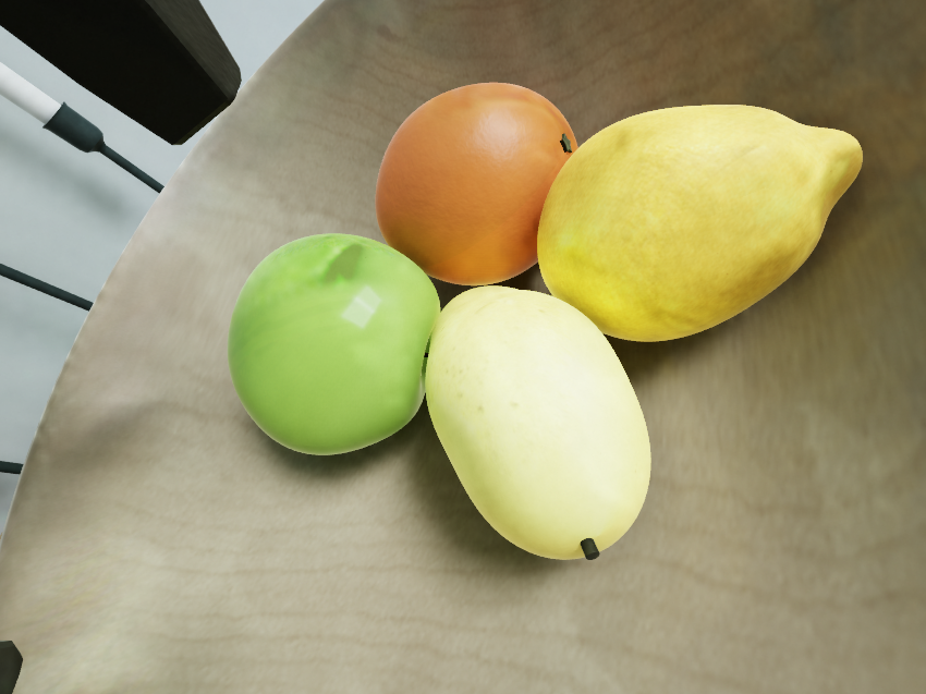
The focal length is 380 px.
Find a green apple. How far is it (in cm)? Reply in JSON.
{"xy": [327, 313], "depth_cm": 11.9}
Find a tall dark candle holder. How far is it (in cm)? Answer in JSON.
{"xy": [27, 281], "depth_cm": 33.8}
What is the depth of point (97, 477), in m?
0.133
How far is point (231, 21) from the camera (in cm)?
48.3
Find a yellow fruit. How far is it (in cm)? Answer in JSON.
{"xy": [709, 252], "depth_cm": 8.9}
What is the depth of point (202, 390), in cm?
17.0
